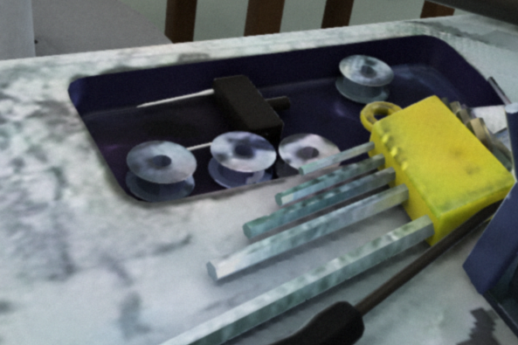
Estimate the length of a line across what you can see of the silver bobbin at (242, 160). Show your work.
Actual size ≈ 1.9 cm
Endpoints: (213, 157), (271, 164)
Size in the image = sqrt((271 - 213)^2 + (164 - 157)^2) = 58 px
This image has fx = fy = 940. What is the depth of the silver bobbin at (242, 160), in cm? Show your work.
Depth = focal length * actual size / size in the image = 940 * 1.9 / 58 = 30.8 cm
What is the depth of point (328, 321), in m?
0.238
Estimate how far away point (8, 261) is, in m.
0.250
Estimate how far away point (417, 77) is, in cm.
39.6
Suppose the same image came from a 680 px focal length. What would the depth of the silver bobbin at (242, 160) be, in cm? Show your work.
Depth = focal length * actual size / size in the image = 680 * 1.9 / 58 = 22.3 cm
